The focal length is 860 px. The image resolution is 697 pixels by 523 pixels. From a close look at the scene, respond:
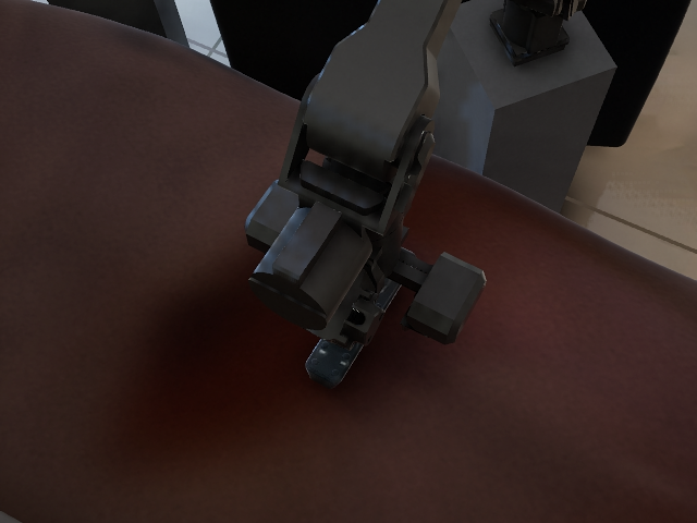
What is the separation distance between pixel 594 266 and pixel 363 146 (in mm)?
397

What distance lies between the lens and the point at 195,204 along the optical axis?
90.9 centimetres

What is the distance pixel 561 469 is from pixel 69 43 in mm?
740

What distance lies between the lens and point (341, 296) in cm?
54.0

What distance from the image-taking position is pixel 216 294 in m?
0.841

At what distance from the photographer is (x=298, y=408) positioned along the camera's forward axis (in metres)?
0.744

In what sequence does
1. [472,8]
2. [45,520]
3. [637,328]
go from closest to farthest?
[45,520] < [637,328] < [472,8]

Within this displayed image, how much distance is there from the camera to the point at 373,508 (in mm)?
696

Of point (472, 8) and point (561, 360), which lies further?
point (472, 8)

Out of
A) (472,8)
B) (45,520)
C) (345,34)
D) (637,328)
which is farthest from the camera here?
(345,34)

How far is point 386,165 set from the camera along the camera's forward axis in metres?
0.506

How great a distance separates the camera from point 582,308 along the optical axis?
0.786 metres

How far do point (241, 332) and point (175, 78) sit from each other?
13.89 inches

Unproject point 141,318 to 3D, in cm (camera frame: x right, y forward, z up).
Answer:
(-20.3, 84.5, -5.6)

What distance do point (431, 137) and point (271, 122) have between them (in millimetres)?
489

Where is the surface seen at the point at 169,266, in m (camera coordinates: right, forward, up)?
(-0.182, 0.873, -0.005)

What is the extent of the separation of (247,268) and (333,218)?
33.7 centimetres

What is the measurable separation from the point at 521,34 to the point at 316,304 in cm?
47.9

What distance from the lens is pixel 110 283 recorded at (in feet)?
2.842

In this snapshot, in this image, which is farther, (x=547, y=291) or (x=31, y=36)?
(x=31, y=36)

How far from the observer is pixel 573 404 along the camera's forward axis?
0.736m

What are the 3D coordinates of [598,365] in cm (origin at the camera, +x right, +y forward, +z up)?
(21.9, 75.4, -9.1)

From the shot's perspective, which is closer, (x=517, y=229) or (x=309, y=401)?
(x=309, y=401)
